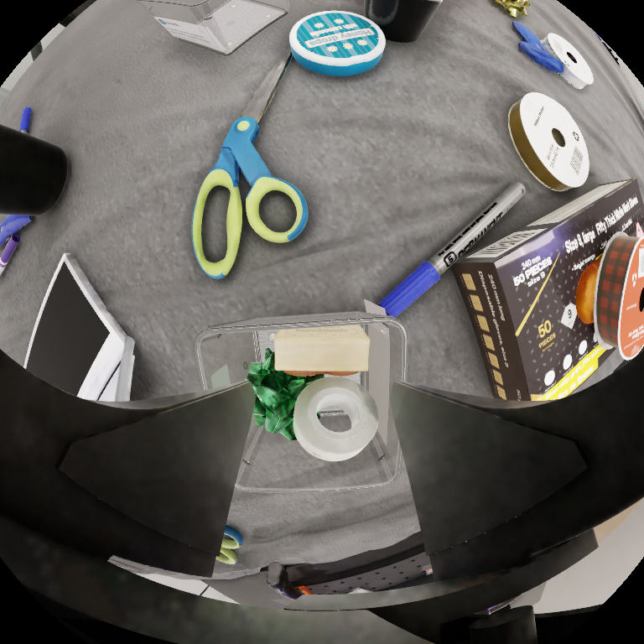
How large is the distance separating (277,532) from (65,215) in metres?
0.41

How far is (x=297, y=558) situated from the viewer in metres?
0.25

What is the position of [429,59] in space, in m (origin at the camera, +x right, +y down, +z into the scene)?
(0.097, -0.236, 0.153)

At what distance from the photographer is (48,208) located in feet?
0.53

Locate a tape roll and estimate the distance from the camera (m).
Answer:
(355, 400), 0.169 m

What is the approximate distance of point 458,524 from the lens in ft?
0.16

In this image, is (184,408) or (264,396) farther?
(264,396)

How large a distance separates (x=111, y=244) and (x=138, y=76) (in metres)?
0.18

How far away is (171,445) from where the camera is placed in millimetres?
48

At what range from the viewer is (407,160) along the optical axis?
0.562 feet

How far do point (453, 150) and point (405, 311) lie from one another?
0.452ft

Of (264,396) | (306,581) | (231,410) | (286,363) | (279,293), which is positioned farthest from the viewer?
(306,581)

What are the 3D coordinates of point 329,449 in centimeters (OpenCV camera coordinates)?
(0.5, 7.2, 14.5)

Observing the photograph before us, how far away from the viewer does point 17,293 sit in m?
0.19

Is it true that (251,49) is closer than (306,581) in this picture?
Yes

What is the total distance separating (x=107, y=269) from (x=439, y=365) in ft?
0.98

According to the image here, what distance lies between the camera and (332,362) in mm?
147

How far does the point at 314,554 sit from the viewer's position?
0.24m
